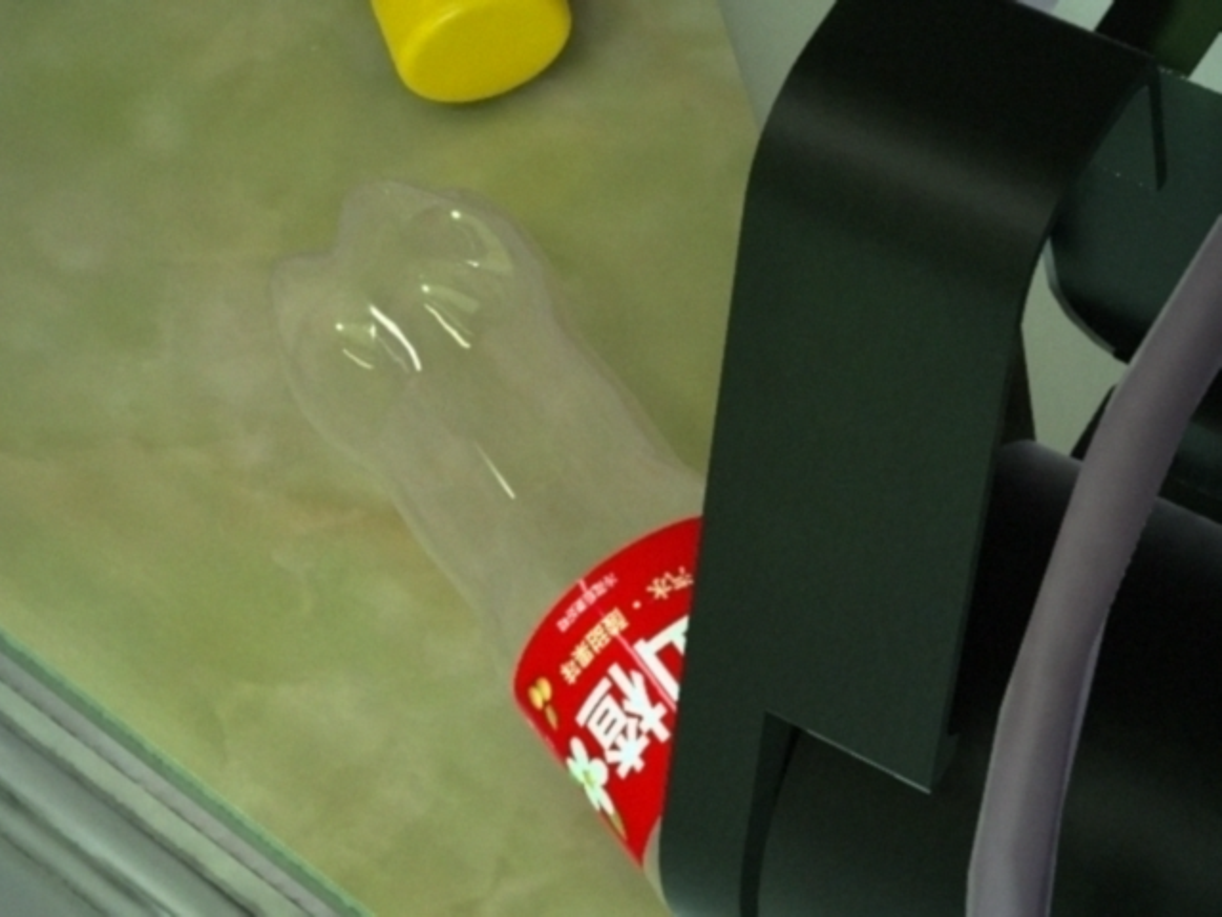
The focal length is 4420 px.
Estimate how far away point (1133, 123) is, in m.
0.40
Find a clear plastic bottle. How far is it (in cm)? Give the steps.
Location: (554, 553)
Opposite edges: (454, 588), (662, 435)
Size in pixels = √((662 − 454)² + (588 − 435)²) = 258 px
True size ≈ 5.1 cm
Distance = focal length × true size ÷ size in pixels = 4420 × 5.1 ÷ 258 = 87.4 cm
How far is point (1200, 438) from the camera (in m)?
0.43
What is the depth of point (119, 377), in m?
0.96
